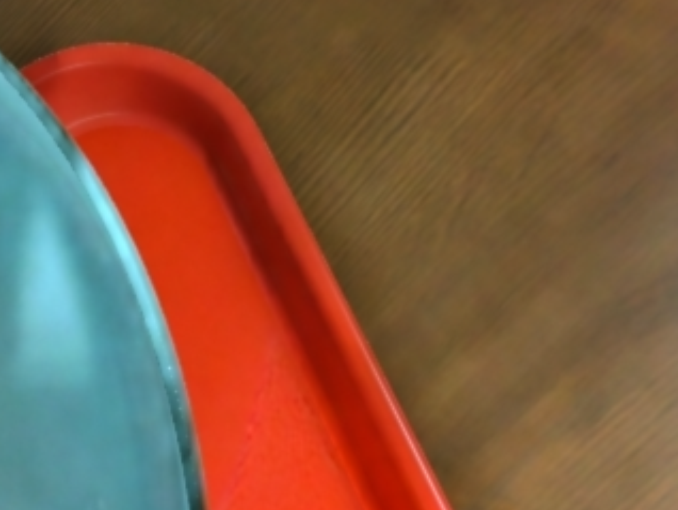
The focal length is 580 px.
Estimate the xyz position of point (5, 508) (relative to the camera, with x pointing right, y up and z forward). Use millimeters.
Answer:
(-52, -40, 81)

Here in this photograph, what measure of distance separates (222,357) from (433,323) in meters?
0.052

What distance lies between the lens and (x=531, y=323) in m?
0.146

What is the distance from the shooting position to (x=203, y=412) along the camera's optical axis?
0.142 meters

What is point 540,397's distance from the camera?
0.469ft

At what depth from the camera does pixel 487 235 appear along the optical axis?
14.9cm

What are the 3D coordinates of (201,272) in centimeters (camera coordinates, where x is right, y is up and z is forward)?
(-3.7, -0.5, 14.8)

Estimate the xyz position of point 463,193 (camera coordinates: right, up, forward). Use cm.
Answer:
(2.8, 1.5, 15.1)

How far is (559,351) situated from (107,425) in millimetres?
103

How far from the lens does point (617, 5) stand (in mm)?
157

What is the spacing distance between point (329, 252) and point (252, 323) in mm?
27

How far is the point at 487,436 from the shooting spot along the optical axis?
0.466 feet

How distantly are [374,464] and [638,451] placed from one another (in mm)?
55

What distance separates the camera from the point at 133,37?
163mm

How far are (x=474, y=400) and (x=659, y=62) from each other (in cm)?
9.0

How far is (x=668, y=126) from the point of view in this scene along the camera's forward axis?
151 millimetres

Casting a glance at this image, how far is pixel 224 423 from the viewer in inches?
5.57

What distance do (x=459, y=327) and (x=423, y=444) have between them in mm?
28
